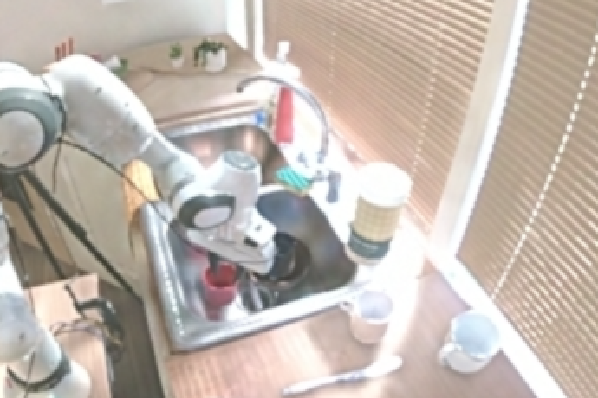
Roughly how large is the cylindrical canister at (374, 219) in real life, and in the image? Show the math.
Real size ≈ 22.3 cm
Opposite edges: (363, 264), (388, 166)
Size in pixels = sqrt((388 - 363)^2 + (264 - 166)^2) = 101 px
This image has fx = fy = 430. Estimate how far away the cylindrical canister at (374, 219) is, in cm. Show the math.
Depth = focal length * real size / size in pixels = 430 * 22.3 / 101 = 94.9 cm
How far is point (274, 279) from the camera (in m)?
1.10
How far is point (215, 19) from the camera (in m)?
2.10
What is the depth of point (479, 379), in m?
0.72
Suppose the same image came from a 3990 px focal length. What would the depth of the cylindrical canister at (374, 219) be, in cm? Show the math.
Depth = focal length * real size / size in pixels = 3990 * 22.3 / 101 = 881.0 cm
